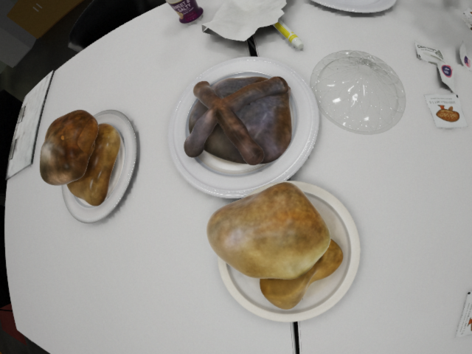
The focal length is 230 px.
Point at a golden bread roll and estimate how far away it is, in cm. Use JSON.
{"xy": [266, 243], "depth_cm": 17.0}
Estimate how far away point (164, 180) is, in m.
0.292
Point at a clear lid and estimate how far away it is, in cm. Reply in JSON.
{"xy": [379, 105], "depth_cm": 21.7}
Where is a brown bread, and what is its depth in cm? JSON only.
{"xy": [262, 107], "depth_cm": 24.1}
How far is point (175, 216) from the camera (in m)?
0.277
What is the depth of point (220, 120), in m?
0.236
